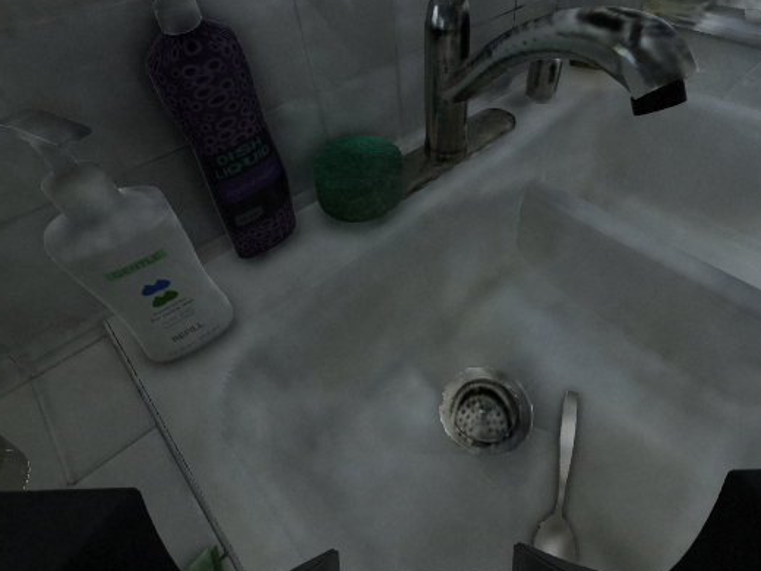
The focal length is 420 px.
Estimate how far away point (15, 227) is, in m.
0.310
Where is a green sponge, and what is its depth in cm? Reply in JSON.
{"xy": [376, 174], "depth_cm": 43.4}
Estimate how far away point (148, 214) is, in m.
0.279
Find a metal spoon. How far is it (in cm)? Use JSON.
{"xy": [556, 539], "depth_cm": 42.4}
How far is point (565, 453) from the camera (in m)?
0.469
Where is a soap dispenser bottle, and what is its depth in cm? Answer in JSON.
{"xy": [164, 277], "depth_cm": 30.4}
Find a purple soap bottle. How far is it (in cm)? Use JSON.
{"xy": [250, 193], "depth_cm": 38.7}
